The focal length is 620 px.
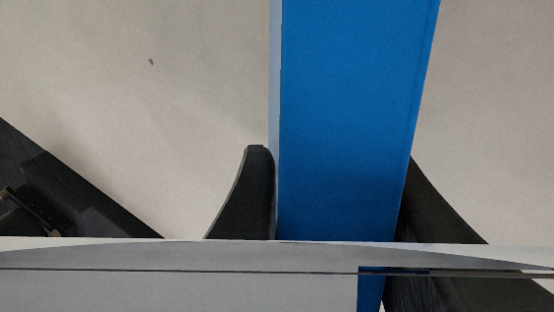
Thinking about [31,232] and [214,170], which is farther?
[31,232]

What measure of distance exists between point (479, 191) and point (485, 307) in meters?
0.156

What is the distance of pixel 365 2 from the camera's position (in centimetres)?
8.4

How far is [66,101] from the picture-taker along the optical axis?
441 millimetres

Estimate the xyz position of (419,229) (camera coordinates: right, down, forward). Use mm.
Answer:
(24, 13, 107)

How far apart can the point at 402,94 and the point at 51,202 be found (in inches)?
17.61

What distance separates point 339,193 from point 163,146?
28.4cm

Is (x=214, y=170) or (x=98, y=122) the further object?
(x=98, y=122)

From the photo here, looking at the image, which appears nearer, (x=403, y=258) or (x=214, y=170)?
(x=403, y=258)

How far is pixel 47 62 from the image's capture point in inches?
16.91

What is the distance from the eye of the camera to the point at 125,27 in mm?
342

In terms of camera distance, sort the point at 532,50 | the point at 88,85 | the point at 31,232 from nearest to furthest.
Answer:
the point at 532,50 → the point at 88,85 → the point at 31,232

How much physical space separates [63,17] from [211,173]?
137mm

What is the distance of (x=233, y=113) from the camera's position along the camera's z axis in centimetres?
31.5

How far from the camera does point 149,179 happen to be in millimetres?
414

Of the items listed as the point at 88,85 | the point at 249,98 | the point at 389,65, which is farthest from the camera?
the point at 88,85

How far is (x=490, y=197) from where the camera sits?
0.768ft

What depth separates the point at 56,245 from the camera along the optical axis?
0.055 ft

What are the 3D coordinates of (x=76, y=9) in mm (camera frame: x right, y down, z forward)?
(-119, -87, 368)

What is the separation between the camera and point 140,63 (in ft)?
1.147

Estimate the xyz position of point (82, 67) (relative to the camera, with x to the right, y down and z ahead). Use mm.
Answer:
(-126, -57, 399)

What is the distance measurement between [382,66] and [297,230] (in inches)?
1.47

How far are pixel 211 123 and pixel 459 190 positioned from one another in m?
0.142
